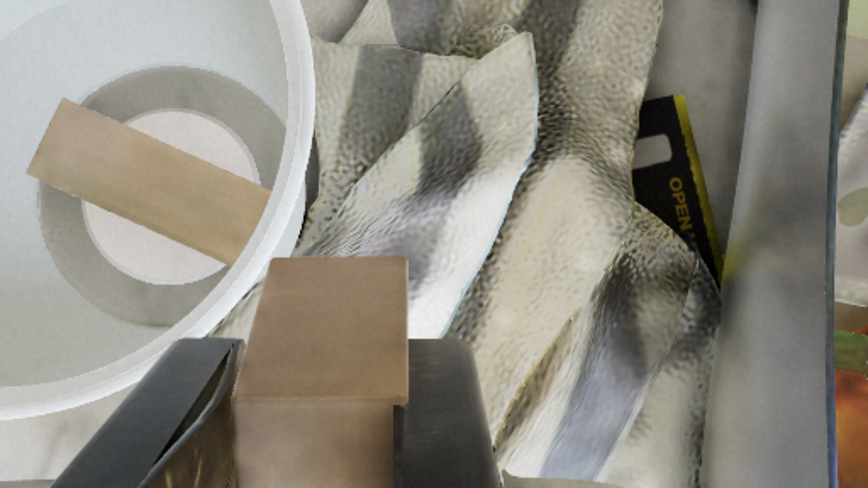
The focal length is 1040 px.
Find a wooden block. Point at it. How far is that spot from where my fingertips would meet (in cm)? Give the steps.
Where the fingertips would meet: at (330, 437), depth ≈ 10.0 cm
Wooden block: at (231, 204), depth ≈ 30.9 cm
Forward = object depth − fingertip depth = 30.9 − 10.0 = 20.9 cm
Right of the fingertips ≈ -5.0 cm
Down from the fingertips ≈ -3.0 cm
Distance = √(forward² + right² + down²) = √(20.9² + (-5.0)² + (-3.0)²) = 21.7 cm
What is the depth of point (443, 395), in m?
0.081
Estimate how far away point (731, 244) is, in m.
0.318
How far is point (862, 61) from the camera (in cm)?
32.9
